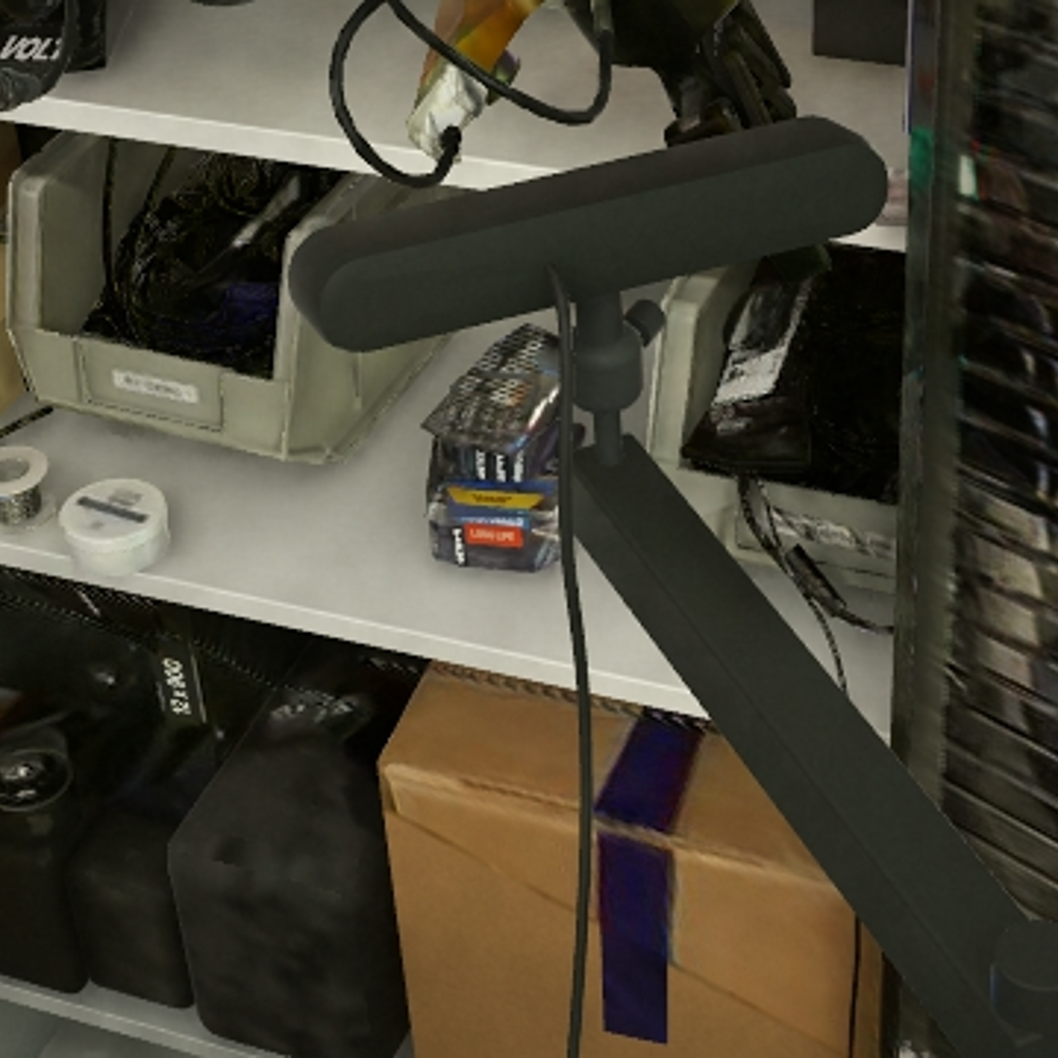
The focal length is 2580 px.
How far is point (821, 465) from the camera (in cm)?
143.9
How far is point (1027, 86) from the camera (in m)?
1.071
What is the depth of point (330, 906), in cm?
165.9
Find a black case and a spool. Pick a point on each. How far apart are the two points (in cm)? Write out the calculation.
Black case: at (89, 903), depth ≈ 179.3 cm
Spool: at (19, 486), depth ≈ 157.4 cm
Difference across the image ≈ 28.7 cm
Depth difference = 179.3 - 157.4 = 21.9 cm
Distance = √(difference across the image² + depth difference²) = √(28.7² + 21.9²) = 36.1 cm
